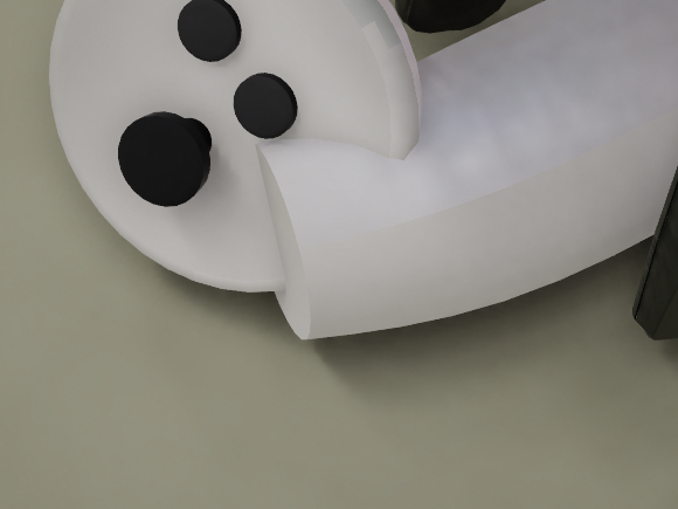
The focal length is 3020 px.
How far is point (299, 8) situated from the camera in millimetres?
396

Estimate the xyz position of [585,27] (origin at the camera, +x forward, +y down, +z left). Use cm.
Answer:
(40.9, -3.1, -3.3)

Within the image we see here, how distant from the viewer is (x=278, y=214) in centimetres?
40.3

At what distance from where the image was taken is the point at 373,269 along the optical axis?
0.398m

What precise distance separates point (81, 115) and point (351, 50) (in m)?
0.043

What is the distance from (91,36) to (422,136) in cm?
4.8

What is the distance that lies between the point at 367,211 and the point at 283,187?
0.012 meters

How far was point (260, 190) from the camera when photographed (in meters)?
0.408

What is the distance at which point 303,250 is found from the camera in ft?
1.300

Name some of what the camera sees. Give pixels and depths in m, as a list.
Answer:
- white vr controller (461,179): 0.398 m

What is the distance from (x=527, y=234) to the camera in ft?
1.320

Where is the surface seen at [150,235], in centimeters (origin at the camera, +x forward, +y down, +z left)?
(41.8, -0.3, 2.6)

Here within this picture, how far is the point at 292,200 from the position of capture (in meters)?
0.397

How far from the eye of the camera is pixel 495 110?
40.1 centimetres
